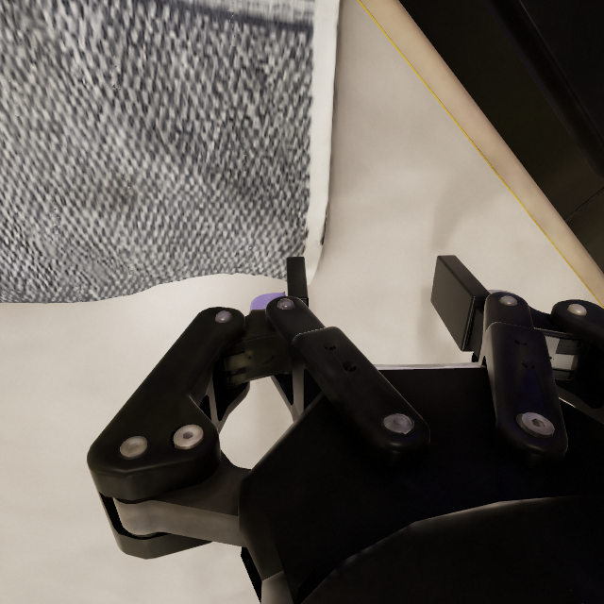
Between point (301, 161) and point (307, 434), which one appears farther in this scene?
point (301, 161)

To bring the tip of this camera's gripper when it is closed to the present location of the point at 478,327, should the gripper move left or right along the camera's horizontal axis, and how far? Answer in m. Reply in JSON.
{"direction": "right", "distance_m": 0.029}

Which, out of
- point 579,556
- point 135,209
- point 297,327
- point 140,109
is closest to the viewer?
point 579,556

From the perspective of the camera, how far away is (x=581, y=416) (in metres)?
0.086

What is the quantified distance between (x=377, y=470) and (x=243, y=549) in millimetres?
30

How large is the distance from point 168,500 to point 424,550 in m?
0.052

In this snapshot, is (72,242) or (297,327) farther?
(72,242)

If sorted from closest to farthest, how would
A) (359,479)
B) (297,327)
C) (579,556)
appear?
1. (579,556)
2. (359,479)
3. (297,327)

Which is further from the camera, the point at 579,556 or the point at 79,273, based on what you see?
the point at 79,273

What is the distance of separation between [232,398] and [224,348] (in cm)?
2.0

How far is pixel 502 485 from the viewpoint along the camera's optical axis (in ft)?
0.232

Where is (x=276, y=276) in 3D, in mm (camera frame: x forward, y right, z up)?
(187, -12, 12)

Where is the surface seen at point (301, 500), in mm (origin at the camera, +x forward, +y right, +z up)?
(69, 0, -33)

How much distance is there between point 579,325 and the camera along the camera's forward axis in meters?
0.114

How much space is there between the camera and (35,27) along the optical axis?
119 mm

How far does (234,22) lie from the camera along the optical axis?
0.129m

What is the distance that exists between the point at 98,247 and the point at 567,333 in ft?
0.547

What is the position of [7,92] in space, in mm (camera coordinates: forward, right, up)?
(129, -92, 65)

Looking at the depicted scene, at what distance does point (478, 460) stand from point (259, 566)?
0.138 ft

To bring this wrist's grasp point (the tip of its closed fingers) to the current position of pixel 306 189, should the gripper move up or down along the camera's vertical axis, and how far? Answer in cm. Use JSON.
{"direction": "up", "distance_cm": 3.1}

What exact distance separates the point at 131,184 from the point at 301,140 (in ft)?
0.209

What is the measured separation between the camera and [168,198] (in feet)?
0.515

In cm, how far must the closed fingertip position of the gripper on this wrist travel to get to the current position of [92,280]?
11.6

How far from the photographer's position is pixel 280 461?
77 millimetres

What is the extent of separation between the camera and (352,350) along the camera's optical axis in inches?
3.74

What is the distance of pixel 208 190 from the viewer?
0.517 ft

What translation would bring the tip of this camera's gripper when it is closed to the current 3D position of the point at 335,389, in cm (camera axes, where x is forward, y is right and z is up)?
(-8.7, -2.1, -3.0)
